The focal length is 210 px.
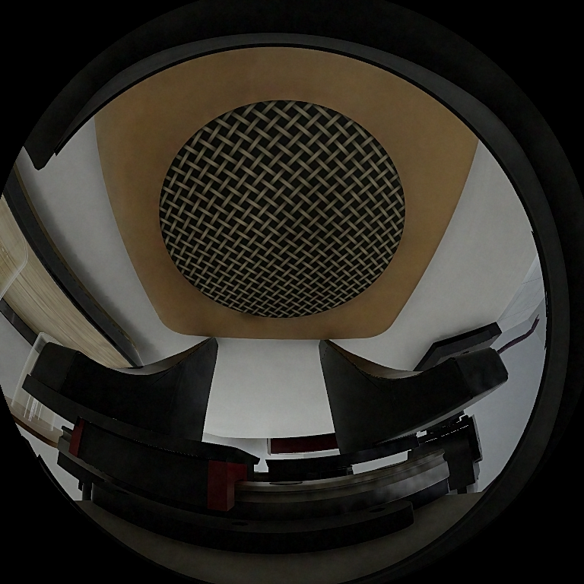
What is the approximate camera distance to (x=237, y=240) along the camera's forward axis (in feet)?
0.26

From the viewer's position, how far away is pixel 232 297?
103 mm

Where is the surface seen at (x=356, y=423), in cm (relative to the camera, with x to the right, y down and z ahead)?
(2.8, 5.8, 7.8)

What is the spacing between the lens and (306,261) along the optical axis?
0.292 ft

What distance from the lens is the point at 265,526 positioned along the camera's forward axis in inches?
0.61

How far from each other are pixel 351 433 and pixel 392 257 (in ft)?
0.28

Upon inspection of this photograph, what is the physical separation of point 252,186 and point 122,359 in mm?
217

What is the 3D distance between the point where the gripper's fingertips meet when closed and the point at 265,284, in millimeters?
53

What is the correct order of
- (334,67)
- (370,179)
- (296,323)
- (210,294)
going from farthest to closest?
1. (296,323)
2. (210,294)
3. (370,179)
4. (334,67)

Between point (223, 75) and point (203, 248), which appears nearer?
point (223, 75)

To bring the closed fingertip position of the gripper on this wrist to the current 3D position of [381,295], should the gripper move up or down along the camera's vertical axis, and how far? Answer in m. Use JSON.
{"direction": "up", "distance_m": 0.028}

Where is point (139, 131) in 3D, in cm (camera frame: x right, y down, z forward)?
(-5.2, -5.4, 4.3)

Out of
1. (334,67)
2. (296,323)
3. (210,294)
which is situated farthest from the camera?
(296,323)

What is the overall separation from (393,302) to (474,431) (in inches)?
7.74

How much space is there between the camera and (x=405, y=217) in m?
0.07

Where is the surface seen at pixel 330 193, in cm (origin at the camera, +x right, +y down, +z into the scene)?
(1.3, -3.5, 6.8)

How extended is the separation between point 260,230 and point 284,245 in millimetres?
11

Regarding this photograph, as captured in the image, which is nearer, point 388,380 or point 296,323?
point 388,380

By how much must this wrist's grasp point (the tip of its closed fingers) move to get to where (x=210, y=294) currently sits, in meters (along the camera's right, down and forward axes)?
(-0.024, -0.028, -0.038)

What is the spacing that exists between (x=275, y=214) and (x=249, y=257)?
0.87 inches

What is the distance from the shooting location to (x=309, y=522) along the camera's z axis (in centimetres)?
1.7

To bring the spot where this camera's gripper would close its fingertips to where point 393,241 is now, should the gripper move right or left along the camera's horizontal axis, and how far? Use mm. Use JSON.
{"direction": "right", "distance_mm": 61}

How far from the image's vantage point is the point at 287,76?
0.04 metres

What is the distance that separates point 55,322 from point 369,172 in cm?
28.9

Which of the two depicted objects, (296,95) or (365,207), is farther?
(365,207)

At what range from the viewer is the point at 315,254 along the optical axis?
0.09 metres

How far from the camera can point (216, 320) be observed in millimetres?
116
